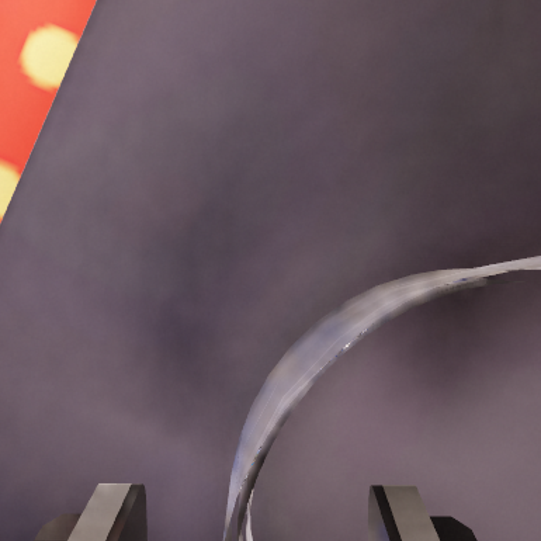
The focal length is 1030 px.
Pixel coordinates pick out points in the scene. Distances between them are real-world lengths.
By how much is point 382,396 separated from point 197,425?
0.04m

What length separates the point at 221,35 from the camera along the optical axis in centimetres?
20.0

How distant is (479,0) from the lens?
0.653 ft

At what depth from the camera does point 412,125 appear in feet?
0.65

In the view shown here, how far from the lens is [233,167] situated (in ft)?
0.66

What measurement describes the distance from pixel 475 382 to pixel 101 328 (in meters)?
0.07

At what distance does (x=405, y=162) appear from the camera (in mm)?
199

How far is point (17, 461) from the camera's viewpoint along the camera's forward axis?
20.1 centimetres

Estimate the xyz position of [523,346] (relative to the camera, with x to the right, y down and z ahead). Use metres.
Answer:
(0.049, 0.015, 0.199)

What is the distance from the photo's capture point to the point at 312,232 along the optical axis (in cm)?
19.9

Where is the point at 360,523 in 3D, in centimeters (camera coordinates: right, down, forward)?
(1.8, 5.0, 20.0)

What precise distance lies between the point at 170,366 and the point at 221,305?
0.01m

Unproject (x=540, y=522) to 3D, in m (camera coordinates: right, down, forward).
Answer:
(0.053, 0.049, 0.200)

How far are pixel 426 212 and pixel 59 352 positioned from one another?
76 millimetres

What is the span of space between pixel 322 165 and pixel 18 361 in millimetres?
71

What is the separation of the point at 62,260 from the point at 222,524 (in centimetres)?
6.1

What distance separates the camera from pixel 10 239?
0.20 m

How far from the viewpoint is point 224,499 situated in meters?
0.20
